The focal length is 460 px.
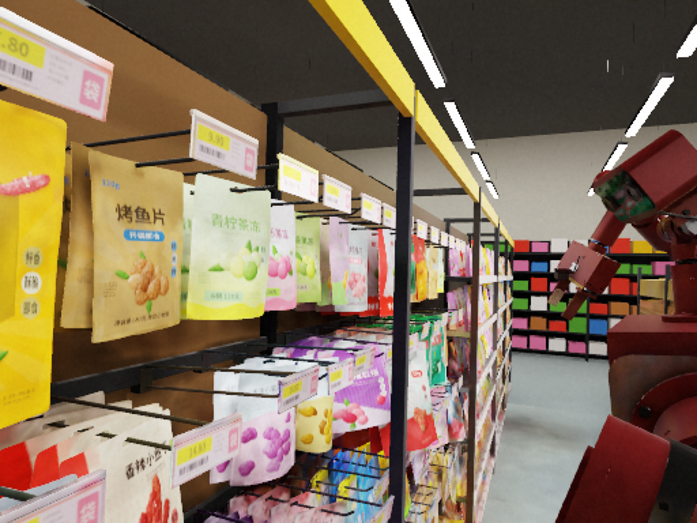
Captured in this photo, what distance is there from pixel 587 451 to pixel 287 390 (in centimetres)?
40.7

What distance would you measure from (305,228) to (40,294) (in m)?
0.61

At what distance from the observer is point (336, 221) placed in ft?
3.41

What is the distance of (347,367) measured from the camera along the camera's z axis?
79.0 centimetres

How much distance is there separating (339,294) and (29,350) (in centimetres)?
67.7

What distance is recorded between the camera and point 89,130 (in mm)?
662

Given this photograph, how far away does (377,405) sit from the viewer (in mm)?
1071

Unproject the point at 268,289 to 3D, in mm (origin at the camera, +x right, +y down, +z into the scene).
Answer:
(-134, 47, 766)

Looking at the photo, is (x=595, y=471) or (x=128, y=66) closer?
(x=595, y=471)

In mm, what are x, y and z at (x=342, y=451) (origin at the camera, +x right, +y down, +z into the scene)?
(-16, 491, 1178)

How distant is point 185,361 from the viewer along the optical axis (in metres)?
0.82

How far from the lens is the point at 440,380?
189.8cm

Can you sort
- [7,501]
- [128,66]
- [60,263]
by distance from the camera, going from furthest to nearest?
[128,66], [60,263], [7,501]

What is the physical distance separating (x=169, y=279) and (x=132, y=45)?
42.1 centimetres

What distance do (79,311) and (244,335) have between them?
0.58 metres

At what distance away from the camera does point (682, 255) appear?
0.54m

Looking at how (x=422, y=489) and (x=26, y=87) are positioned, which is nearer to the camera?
(x=26, y=87)

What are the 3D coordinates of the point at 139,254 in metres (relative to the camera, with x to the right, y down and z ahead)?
(-0.235, -0.008, 0.513)

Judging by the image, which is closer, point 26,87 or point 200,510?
point 26,87

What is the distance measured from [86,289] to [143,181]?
0.469ft

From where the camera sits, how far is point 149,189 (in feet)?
1.77

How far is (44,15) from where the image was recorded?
1.966 feet

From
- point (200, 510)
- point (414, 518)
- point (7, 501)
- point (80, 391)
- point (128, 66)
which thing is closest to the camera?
point (7, 501)
